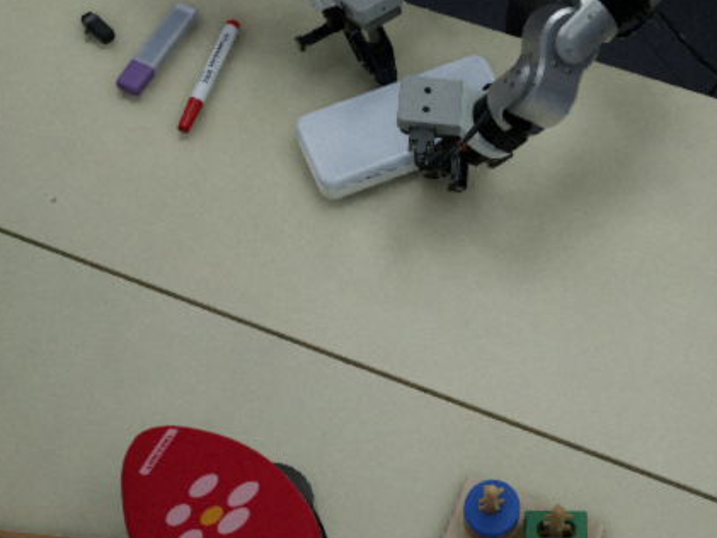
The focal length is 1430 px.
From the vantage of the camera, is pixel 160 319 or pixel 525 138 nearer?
pixel 525 138

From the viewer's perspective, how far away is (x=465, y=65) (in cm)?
138.8

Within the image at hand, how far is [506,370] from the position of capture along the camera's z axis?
4.144 ft

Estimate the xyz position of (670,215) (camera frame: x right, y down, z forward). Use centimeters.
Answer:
(29.0, -5.0, 132.7)

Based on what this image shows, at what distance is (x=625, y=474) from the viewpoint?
121.0 centimetres

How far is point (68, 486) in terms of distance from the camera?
1.239m

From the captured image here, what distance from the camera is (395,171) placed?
1354mm

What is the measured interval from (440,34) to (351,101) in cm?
13.7

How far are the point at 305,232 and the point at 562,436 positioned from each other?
30.9 cm

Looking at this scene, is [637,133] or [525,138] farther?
[637,133]

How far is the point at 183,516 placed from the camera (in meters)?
1.087

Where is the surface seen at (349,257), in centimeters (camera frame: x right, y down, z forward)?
(-0.8, -1.0, 132.8)

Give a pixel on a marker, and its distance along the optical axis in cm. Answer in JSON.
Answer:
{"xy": [183, 14], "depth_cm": 146.1}

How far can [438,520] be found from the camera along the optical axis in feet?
3.943

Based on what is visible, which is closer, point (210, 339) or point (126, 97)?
point (210, 339)

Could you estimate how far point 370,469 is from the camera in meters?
1.228

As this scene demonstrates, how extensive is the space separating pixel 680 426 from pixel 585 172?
26.7 centimetres

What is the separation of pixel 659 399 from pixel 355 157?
0.358 metres
